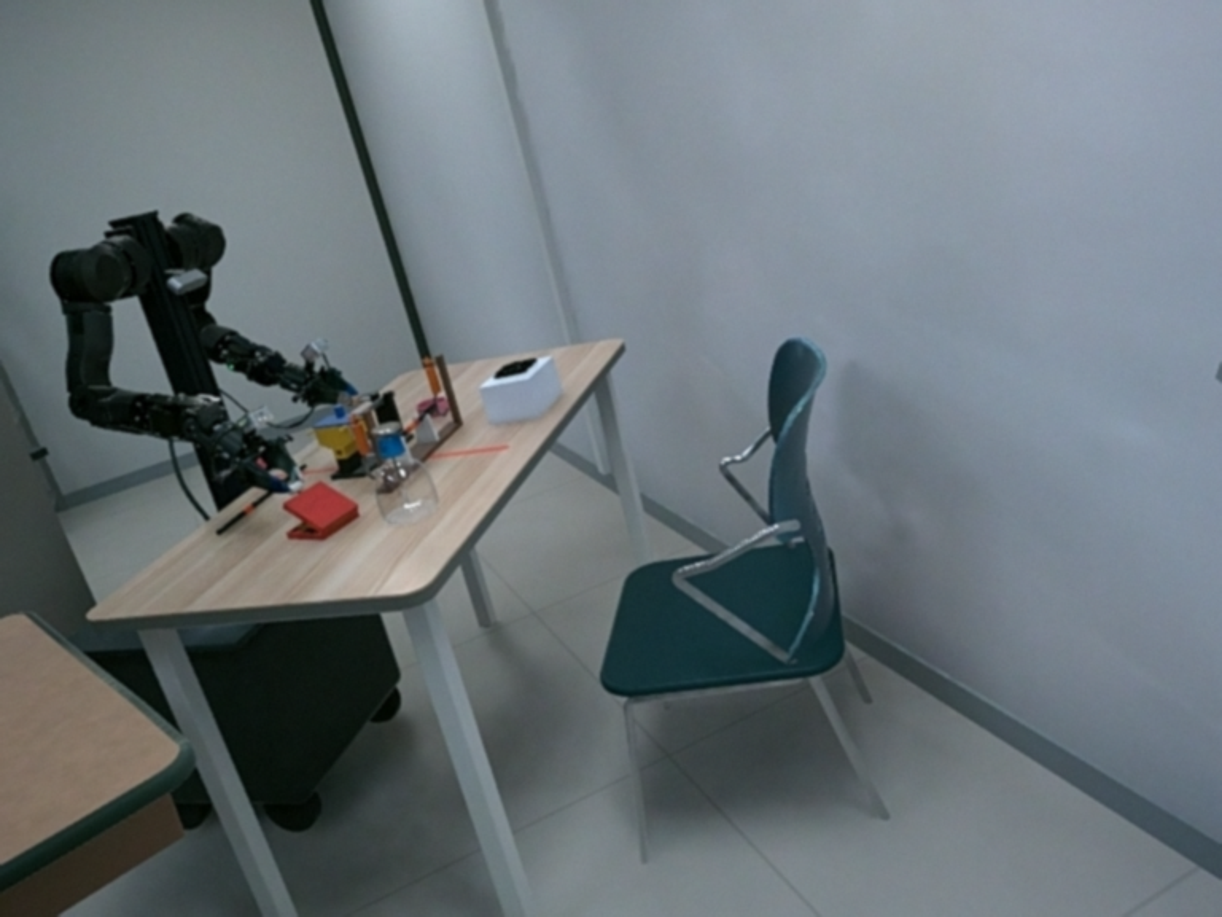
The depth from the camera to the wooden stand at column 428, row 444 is 6.6 ft.
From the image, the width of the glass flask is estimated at 0.3 ft.
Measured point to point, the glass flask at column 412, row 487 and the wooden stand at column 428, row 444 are 1.2 ft apart.
